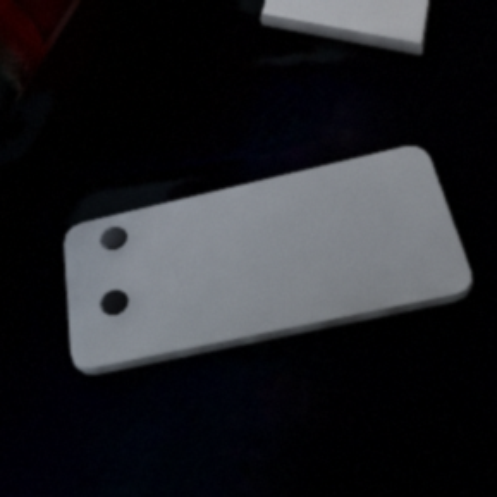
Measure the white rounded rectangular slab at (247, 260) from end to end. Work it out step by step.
Real size ≈ 16.3 cm
Endpoints: (67, 298), (452, 219)
Size in the image = √((452 - 67)² + (298 - 219)²) = 393 px
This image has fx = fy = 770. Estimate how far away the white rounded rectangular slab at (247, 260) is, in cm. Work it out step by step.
Depth = focal length × real size / size in the image = 770 × 16.3 / 393 = 31.9 cm
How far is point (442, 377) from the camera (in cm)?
29.8
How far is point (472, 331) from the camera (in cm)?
30.8
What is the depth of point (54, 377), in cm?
31.3
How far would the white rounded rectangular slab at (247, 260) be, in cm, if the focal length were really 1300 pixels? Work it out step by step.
Depth = focal length × real size / size in the image = 1300 × 16.3 / 393 = 53.9 cm
